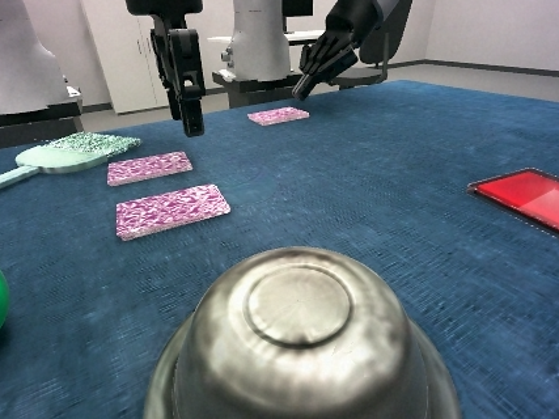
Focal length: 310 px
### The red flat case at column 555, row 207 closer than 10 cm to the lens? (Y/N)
N

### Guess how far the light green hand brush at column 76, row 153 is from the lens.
It's roughly 38.3 cm from the lens.

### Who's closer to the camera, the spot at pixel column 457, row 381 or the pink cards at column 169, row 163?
Looks like the spot at pixel column 457, row 381.

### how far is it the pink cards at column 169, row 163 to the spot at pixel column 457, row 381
My estimate is 32.9 cm.

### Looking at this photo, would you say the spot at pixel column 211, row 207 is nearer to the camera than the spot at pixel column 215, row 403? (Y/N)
N

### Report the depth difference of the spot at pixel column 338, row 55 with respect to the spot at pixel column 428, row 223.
by 23.2 cm

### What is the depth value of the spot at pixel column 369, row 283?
It's roughly 13.1 cm from the lens.

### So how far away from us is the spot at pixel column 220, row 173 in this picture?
34.3 cm.

